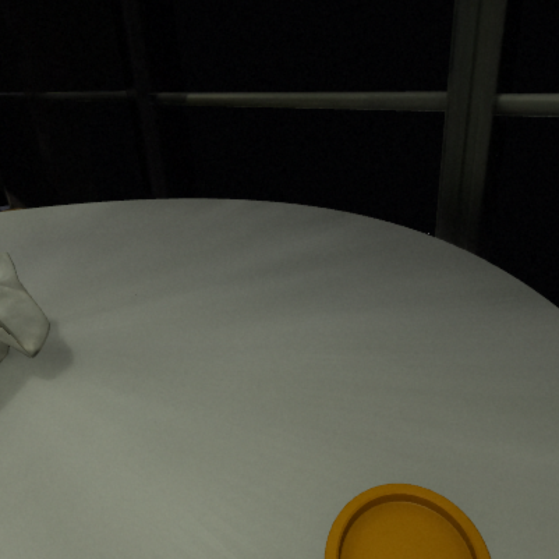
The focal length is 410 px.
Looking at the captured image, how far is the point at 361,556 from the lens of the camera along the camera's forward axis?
130mm

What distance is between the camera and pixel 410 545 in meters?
0.130

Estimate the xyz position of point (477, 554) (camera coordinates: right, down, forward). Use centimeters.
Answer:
(6.4, 8.3, 12.0)

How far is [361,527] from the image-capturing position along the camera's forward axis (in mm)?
138

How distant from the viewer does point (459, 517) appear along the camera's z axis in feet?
0.427

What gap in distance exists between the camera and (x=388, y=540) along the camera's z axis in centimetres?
13.3

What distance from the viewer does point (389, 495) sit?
0.468 ft

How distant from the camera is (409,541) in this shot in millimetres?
131

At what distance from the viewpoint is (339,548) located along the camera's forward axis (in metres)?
0.130

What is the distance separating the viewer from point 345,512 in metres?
0.139
